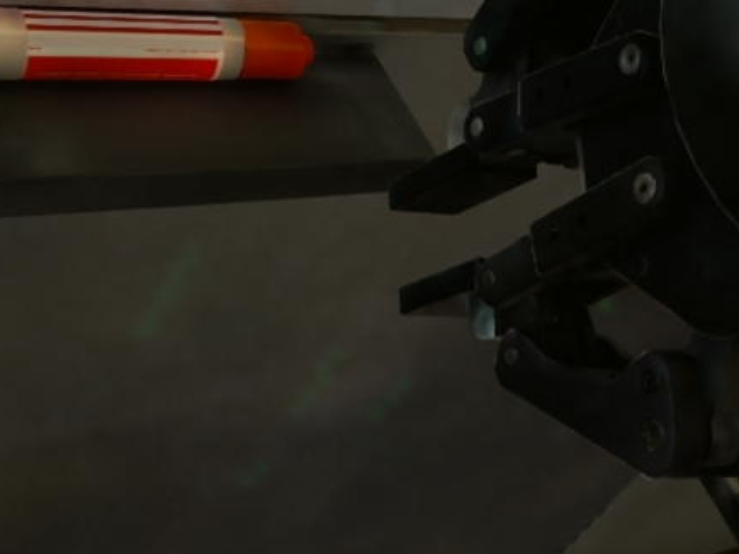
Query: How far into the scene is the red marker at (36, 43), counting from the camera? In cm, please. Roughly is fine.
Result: 42
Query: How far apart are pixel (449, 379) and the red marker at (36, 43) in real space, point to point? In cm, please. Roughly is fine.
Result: 46
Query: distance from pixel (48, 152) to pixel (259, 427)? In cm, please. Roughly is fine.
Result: 38
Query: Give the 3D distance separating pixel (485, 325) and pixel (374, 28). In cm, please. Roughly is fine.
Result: 25
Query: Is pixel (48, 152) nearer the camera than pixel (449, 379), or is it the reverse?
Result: pixel (48, 152)
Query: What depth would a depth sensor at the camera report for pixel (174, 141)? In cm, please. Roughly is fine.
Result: 44
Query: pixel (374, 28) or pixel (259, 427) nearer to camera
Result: pixel (374, 28)
